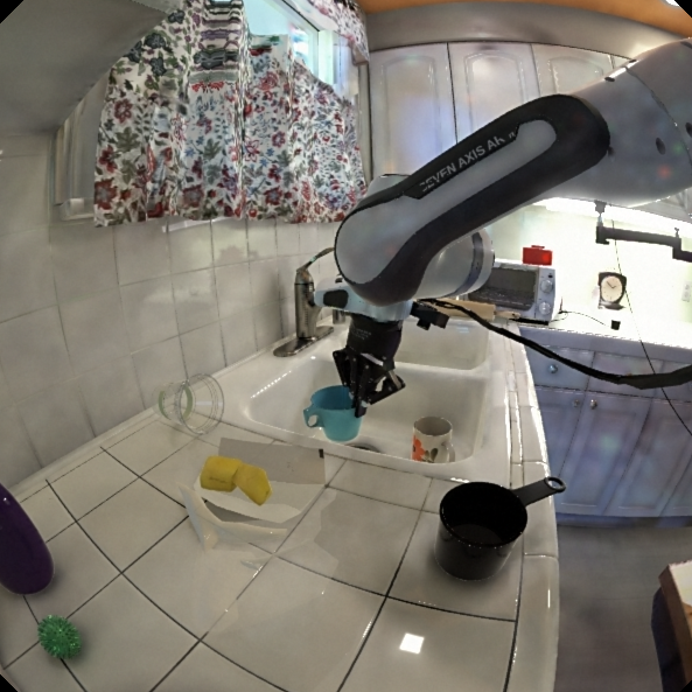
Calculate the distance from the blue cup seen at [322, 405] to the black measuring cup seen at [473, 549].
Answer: About 40.1 centimeters.
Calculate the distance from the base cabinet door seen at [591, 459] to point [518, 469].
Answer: About 102.7 centimeters.
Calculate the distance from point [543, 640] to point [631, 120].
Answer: About 37.2 centimeters.
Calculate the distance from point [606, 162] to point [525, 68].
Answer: About 142.9 centimeters.
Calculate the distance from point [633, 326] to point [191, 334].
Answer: About 154.1 centimeters.
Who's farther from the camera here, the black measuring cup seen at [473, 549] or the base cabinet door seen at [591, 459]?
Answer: The base cabinet door lies farther out.
